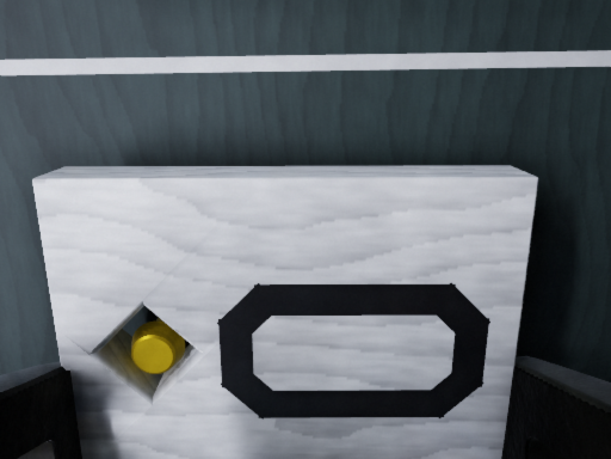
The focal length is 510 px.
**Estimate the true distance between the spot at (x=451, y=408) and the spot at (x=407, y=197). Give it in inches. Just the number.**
1.3

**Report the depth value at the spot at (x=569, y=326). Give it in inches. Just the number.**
3.7

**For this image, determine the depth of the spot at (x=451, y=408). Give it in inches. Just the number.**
3.0

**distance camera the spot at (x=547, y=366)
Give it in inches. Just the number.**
2.9

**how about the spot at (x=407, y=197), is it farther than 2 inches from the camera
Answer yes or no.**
Yes

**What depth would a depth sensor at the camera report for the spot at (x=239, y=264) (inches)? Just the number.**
2.8

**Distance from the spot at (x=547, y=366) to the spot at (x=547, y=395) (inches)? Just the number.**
0.3

